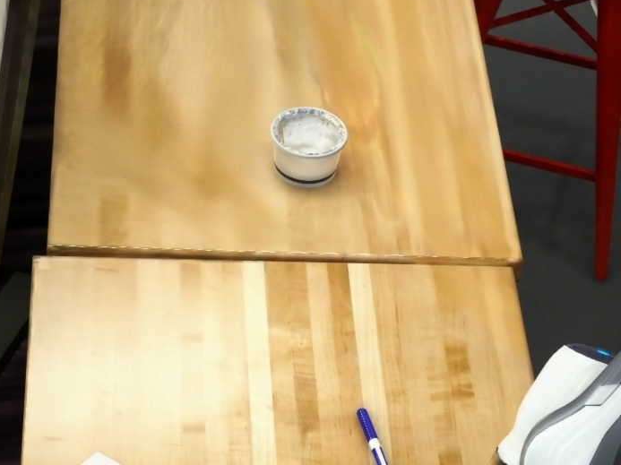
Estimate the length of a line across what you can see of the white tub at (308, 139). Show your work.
Actual size ≈ 10.7 cm
Edges: (309, 106), (309, 187)
Size in pixels = 187 - 106 = 81 px
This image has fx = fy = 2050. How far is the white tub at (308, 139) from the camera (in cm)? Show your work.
Distance from the camera = focal length * actual size / size in pixels = 2050 * 10.7 / 81 = 270.8 cm
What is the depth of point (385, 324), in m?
2.461
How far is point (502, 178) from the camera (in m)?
2.676
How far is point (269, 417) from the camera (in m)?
2.336
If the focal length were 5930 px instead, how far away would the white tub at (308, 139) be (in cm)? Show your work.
Distance from the camera = focal length * actual size / size in pixels = 5930 * 10.7 / 81 = 783.3 cm
